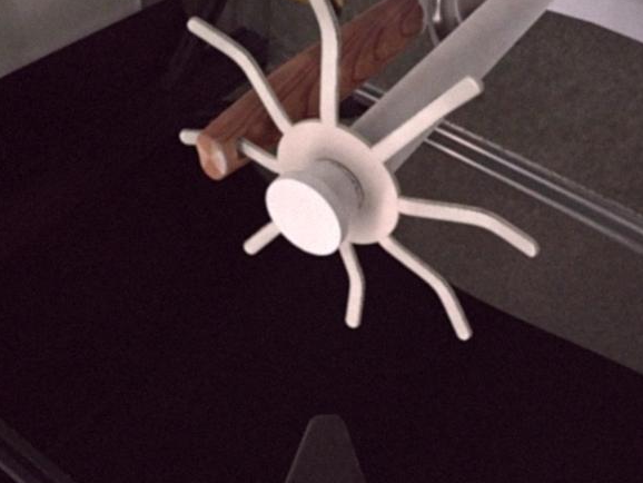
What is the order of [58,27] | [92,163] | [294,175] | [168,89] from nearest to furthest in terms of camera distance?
[294,175]
[92,163]
[168,89]
[58,27]

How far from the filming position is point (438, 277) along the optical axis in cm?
19.7

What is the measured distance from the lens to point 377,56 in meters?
0.251

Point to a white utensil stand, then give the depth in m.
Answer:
(334, 193), 0.174 m

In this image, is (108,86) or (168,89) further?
(108,86)

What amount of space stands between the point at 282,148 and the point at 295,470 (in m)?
0.116

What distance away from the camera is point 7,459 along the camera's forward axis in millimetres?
938

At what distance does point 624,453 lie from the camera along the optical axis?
1426mm

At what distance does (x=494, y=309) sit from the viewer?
171.6 cm

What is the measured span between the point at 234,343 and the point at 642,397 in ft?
3.042

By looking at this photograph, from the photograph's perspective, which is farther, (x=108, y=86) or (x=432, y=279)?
(x=108, y=86)

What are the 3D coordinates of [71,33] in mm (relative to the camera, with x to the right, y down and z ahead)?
(-570, -473, 1574)

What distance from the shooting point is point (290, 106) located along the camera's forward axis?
22.2 centimetres

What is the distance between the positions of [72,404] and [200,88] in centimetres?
72.5

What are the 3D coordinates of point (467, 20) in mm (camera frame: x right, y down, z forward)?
(51, -78, 240)

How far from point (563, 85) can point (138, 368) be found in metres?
1.047

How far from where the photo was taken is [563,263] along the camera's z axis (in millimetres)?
1509

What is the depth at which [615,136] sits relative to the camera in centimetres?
125.1
